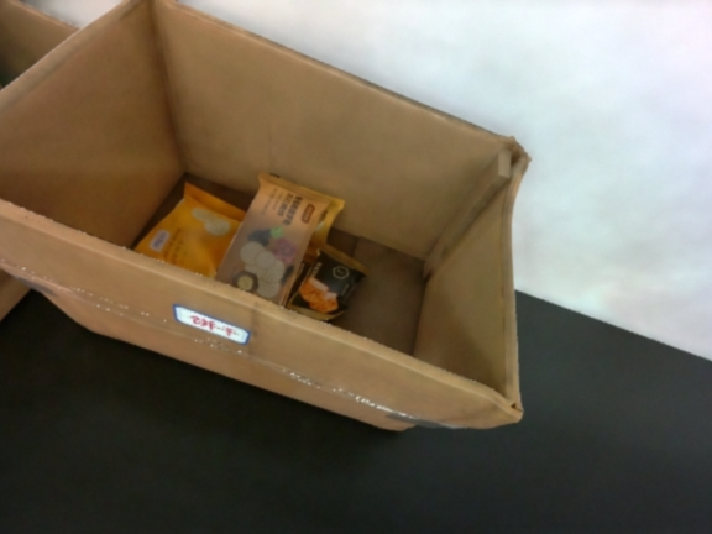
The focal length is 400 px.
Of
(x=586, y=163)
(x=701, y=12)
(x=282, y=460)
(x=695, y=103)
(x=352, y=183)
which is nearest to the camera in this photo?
(x=701, y=12)

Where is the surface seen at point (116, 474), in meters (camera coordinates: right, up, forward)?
(-0.165, -0.144, 0.290)

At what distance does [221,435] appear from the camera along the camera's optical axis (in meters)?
0.314

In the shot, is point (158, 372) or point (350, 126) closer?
point (350, 126)

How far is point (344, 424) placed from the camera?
336mm

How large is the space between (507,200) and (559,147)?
0.076 m

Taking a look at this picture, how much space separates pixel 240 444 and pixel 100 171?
0.723ft

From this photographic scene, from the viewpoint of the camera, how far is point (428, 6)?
22.7 cm

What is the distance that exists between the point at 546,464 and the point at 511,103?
0.321 metres

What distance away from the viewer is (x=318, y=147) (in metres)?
0.324

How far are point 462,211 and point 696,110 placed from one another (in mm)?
160

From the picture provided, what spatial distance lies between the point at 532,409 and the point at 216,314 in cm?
32.7

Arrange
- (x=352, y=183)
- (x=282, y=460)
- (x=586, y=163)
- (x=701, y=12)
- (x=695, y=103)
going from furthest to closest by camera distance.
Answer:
(x=352, y=183) → (x=282, y=460) → (x=586, y=163) → (x=695, y=103) → (x=701, y=12)

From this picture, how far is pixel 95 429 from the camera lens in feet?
0.982

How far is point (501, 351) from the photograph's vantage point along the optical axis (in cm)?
20.5

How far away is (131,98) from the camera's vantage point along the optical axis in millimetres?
284

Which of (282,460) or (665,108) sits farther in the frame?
(282,460)

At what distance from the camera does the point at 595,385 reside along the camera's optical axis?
409 mm

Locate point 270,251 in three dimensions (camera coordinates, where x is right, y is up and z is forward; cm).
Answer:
(-6.7, 1.2, 32.4)

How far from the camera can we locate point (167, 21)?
0.268 metres

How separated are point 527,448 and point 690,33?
0.338m

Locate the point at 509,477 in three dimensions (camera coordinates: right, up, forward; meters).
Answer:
(0.139, -0.190, 0.346)

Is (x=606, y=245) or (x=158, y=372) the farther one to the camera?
(x=606, y=245)
